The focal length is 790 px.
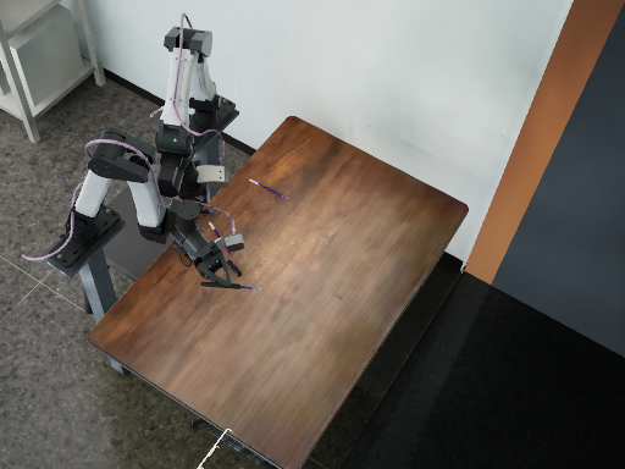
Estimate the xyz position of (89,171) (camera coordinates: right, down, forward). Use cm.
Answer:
(-49.6, -14.0, 175.2)

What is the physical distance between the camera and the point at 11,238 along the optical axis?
9.619 ft

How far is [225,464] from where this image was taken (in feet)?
8.188

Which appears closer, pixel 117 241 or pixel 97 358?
pixel 117 241

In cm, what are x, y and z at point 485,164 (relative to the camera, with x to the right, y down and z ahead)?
(55.3, -22.5, 251.7)

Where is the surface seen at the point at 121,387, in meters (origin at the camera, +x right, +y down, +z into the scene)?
(-0.637, 0.511, 2.622)

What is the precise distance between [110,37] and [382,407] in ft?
6.014

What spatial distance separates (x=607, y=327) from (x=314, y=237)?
124.2 cm

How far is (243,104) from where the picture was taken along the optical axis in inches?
118.84

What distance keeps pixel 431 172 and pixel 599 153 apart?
61.4 cm

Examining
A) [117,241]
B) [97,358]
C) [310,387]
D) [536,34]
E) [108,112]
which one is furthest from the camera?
[108,112]

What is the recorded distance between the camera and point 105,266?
2.157m

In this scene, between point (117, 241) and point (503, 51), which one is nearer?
point (503, 51)

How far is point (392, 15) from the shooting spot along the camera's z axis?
7.554ft

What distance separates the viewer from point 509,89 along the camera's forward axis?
7.393 ft

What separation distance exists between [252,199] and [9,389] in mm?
1115

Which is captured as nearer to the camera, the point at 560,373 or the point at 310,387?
the point at 310,387

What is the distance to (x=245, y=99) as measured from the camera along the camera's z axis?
9.803ft

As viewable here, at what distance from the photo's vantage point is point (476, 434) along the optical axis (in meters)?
2.604

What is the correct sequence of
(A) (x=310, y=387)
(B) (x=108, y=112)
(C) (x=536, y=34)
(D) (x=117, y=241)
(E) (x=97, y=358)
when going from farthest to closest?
(B) (x=108, y=112) > (E) (x=97, y=358) > (D) (x=117, y=241) > (C) (x=536, y=34) > (A) (x=310, y=387)

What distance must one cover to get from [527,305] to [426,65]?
1043mm

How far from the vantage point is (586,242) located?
2508 mm

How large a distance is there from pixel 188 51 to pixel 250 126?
1.255m
